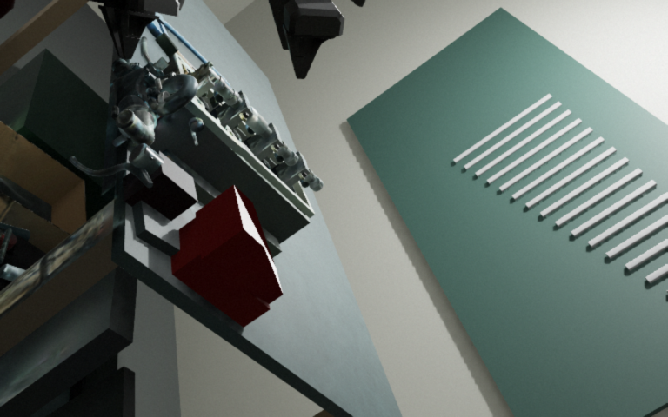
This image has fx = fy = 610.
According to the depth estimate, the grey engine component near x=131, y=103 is 84.2 cm from the camera.
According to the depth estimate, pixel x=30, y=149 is 157.3 cm from the camera.
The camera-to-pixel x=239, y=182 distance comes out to 101.2 cm.
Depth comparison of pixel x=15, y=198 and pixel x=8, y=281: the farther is pixel x=15, y=198.
